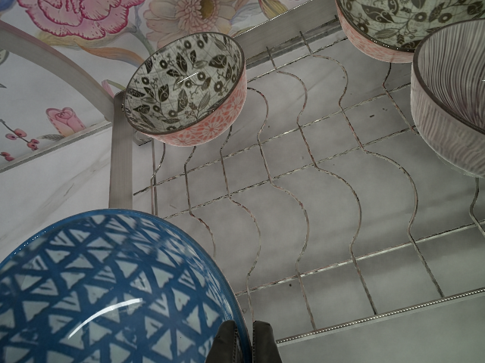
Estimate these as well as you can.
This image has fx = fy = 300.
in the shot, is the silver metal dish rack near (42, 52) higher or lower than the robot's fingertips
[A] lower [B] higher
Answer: B
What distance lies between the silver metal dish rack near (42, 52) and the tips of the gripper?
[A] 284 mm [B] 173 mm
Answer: A
